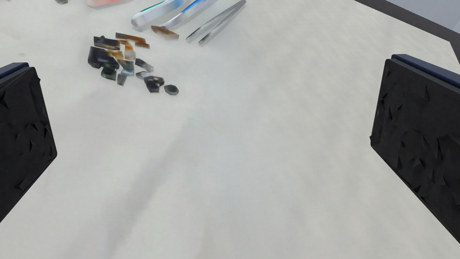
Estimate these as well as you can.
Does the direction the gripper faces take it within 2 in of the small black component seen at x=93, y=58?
No.
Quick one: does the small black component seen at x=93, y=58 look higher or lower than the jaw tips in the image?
Higher.
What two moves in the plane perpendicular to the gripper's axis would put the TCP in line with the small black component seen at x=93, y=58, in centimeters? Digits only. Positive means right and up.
-8.8, -2.3
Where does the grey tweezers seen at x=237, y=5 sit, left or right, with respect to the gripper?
right
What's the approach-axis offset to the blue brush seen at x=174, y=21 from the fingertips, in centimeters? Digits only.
23.7
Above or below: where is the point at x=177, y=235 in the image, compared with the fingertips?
Below.
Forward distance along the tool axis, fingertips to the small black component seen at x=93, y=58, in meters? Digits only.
0.165
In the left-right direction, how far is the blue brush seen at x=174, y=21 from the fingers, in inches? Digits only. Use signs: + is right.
-1.4
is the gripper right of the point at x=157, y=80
Yes.
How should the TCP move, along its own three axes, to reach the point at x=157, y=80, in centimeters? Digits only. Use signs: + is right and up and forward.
-4.2, -4.0, 16.2
